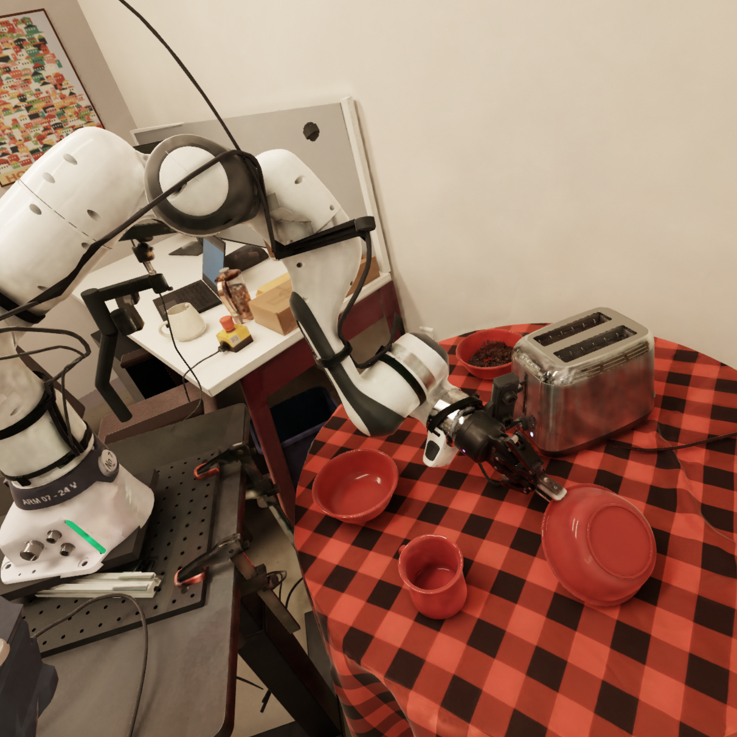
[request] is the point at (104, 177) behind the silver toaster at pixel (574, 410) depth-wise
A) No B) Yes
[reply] A
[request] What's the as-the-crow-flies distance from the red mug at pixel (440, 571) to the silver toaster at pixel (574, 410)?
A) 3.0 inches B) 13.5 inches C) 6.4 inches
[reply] B
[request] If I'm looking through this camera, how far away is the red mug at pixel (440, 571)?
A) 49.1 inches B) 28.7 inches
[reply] B
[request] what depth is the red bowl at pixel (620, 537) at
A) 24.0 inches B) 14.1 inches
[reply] A
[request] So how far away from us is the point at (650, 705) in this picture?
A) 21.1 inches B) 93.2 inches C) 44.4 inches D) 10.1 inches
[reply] A
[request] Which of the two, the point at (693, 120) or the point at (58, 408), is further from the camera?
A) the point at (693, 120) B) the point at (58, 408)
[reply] A
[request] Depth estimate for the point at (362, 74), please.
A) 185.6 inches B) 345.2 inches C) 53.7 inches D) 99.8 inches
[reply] C
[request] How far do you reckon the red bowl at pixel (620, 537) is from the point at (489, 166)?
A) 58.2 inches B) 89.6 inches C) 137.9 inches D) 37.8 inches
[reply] D
